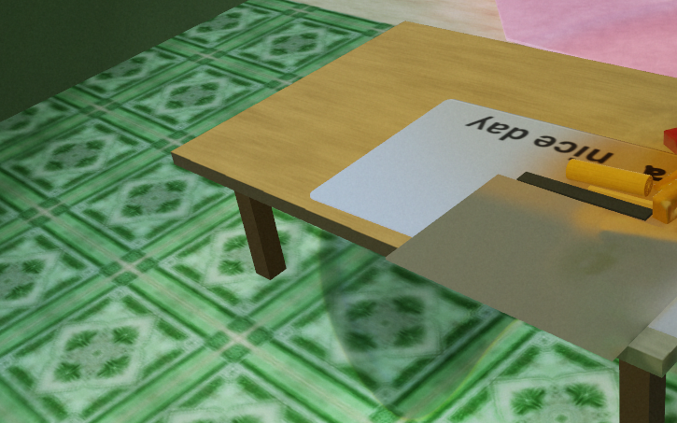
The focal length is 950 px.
Q1. If you stretched a string from the grey rectangular sheet near (587, 257) straight to the dark flat strip near (627, 211), how long would it be? No need to be exact.
A1. ~0.10 m

Q2. If you stretched a string from the spot at pixel (456, 155) straight to the yellow wooden block near (671, 200), how long would it be? No need to be exact.
A2. ~0.31 m

Q3. If you stretched a string from the spot at pixel (574, 342) straight to the spot at pixel (490, 159), how long would it be? No need to be exact.
A3. ~0.38 m

Q4. If you stretched a string from the spot at pixel (445, 194) straight to the spot at pixel (436, 223), how long would it be? No need to be exact.
A4. ~0.07 m

